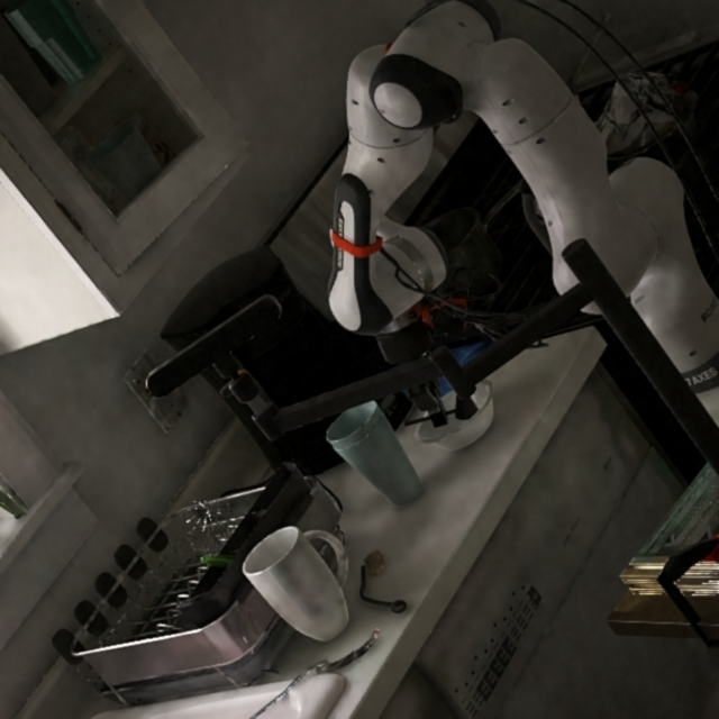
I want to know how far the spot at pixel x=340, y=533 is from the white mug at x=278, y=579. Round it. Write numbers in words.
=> Thirty centimetres
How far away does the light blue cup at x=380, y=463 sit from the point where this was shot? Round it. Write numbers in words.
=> Three hundred forty-two centimetres
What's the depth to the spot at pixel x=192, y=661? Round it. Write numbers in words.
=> Three hundred twenty-nine centimetres
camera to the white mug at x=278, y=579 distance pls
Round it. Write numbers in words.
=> Three hundred twenty centimetres
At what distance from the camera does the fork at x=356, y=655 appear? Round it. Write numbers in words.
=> Three hundred eighteen centimetres
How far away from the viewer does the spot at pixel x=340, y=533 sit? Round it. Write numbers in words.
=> Three hundred forty-nine centimetres
